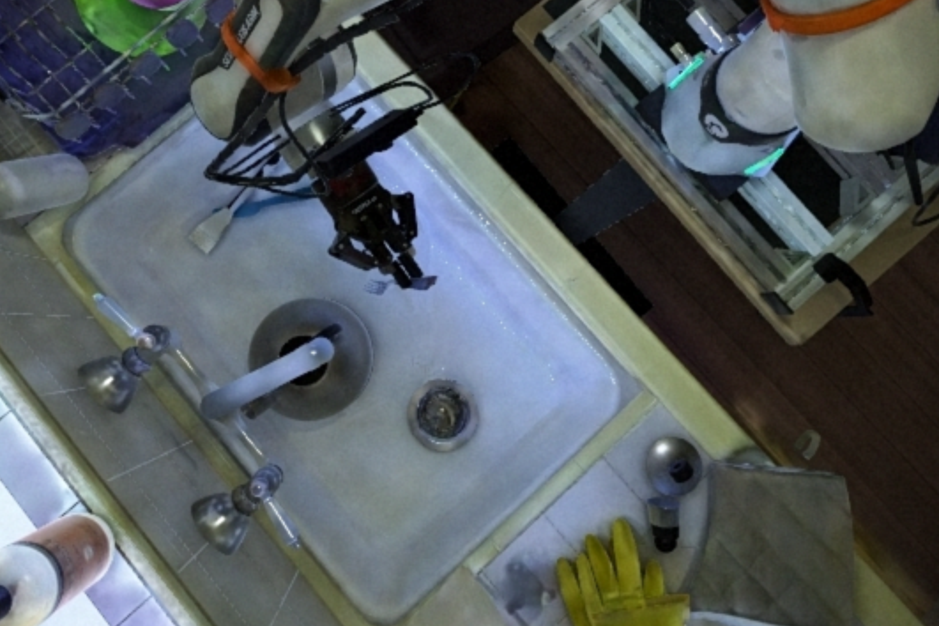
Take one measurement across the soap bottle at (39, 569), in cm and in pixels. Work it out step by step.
Physical span ≈ 6.3 cm
Endpoints: (22, 537), (60, 608)
Span in pixels = √((60 − 22)² + (608 − 537)²) = 81 px
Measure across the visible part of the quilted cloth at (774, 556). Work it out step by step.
Physical span ≈ 18.1 cm
Endpoints: (705, 549), (853, 564)
Span in pixels = √((853 − 705)² + (564 − 549)²) = 149 px
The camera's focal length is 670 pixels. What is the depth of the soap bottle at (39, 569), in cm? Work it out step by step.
Distance from the camera = focal length × physical span / span in pixels = 670 × 6.3 / 81 = 52.1 cm
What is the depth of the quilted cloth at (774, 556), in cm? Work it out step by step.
Distance from the camera = focal length × physical span / span in pixels = 670 × 18.1 / 149 = 81.4 cm
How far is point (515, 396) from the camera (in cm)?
109.1
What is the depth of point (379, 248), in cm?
81.2
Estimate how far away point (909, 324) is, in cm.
184.3
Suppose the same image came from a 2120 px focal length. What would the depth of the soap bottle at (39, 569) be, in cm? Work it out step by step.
Distance from the camera = focal length × physical span / span in pixels = 2120 × 6.3 / 81 = 164.9 cm
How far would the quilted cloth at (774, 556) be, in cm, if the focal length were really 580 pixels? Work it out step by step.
Distance from the camera = focal length × physical span / span in pixels = 580 × 18.1 / 149 = 70.5 cm
